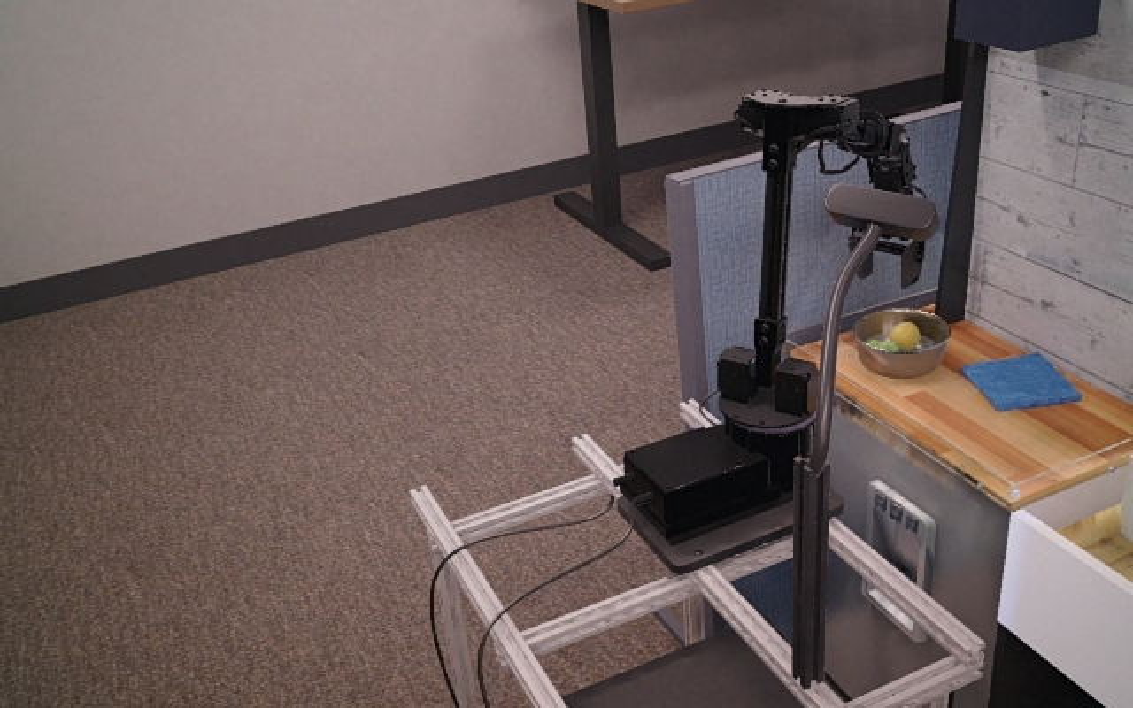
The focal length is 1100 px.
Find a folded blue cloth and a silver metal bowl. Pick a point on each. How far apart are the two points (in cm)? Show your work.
Folded blue cloth: pixel (1011, 388), depth: about 128.2 cm
Silver metal bowl: pixel (873, 356), depth: about 133.0 cm
Offset in the image plane: about 15.3 cm
Depth offset = 133.0 - 128.2 = 4.8 cm
Straight-line distance = sqrt(offset in the image plane^2 + depth offset^2) = sqrt(15.3^2 + 4.8^2) = 16.0 cm
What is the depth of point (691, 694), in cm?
103.0
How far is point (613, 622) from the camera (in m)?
1.05
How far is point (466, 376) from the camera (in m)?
2.55
